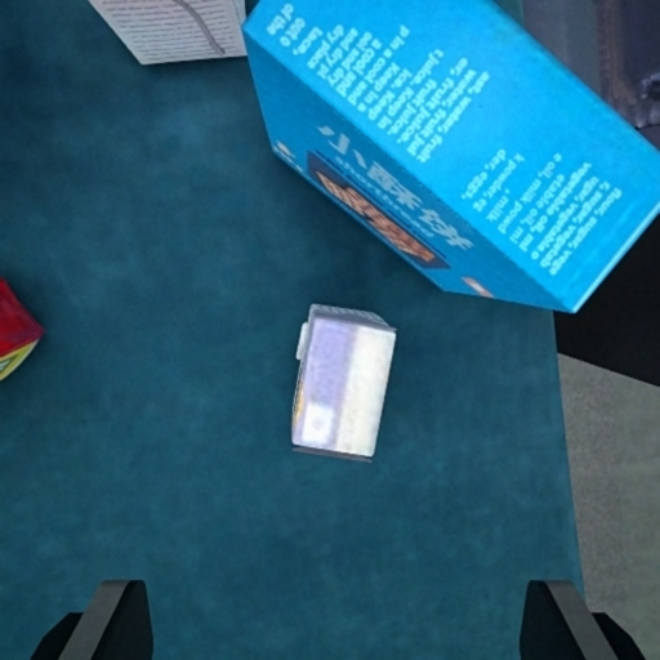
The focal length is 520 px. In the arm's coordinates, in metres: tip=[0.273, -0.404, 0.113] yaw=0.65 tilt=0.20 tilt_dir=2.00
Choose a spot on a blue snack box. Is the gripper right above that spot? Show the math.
Blue snack box: at (478, 170)
Going straight down, the gripper lands at: (318, 409)
Offset right in the image ≈ 0.048 m
Offset up in the image ≈ 0.096 m
Image right, in the arm's axes = (cos(yaw), sin(yaw)) = (cos(0.65), sin(0.65)) = (0.796, 0.605)
Image up, in the arm's axes = (-sin(yaw), cos(yaw)) = (-0.605, 0.796)
Move = offset right · image right + offset up · image up = 0.048 · (0.796, 0.605) + 0.096 · (-0.605, 0.796) = (-0.020, 0.105) m
New position = tip + move = (0.273, -0.404) + (-0.020, 0.105) = (0.253, -0.299) m
Distance to move = √((-0.020)² + 0.105²) = 0.107 m
Lined up (within 0.02 m)? 0.107 ≥ 0.02, so no
